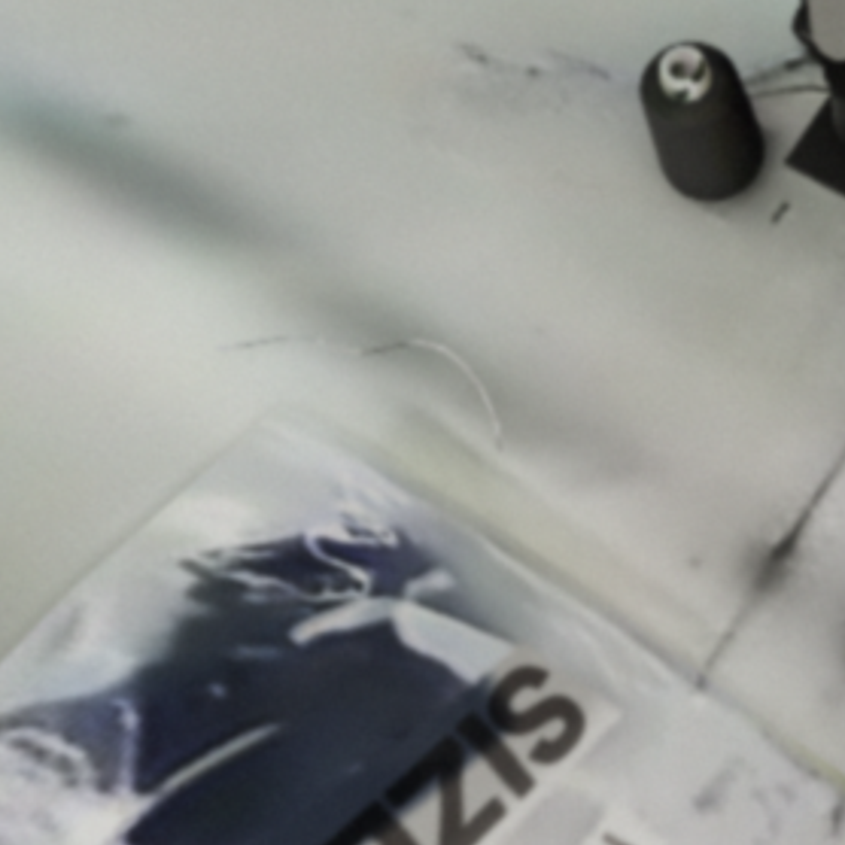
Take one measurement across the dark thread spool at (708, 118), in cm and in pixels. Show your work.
Actual span ~ 5.8 cm
Edges: (650, 138), (750, 104)
Span in the image = sqrt((750 - 650)**2 + (138 - 104)**2) = 106 px
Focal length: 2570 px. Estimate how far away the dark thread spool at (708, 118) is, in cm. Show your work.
Depth = focal length * actual span / span in the image = 2570 * 5.8 / 106 = 140.6 cm
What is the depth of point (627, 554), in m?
1.427
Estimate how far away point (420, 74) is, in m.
1.544
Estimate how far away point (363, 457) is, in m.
1.464
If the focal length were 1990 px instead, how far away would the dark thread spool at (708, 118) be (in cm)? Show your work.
Depth = focal length * actual span / span in the image = 1990 * 5.8 / 106 = 108.9 cm
